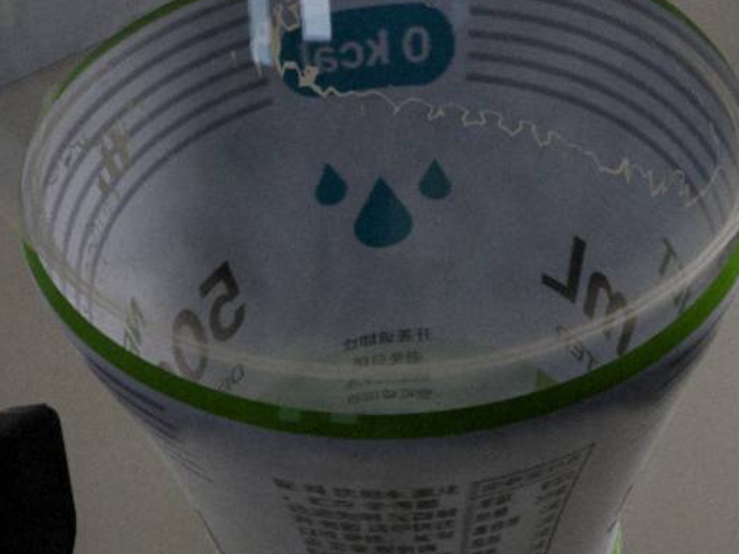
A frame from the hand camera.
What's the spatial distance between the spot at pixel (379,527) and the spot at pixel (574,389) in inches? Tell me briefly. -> Somewhere around 0.9 in.
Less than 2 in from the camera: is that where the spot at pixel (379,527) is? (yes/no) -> no
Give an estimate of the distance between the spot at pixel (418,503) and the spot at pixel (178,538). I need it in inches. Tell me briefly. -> Roughly 6.1 in.
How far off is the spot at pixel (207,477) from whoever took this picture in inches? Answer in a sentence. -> It's 3.2 in away.
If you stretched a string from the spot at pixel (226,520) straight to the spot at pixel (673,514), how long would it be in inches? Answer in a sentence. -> I get 5.9 in.
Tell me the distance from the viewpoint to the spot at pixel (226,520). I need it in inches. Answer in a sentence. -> The spot at pixel (226,520) sits about 3.6 in away.
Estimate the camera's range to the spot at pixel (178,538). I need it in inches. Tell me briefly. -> 8.5 in or so.
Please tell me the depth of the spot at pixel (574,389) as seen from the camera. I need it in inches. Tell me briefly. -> About 2.7 in.
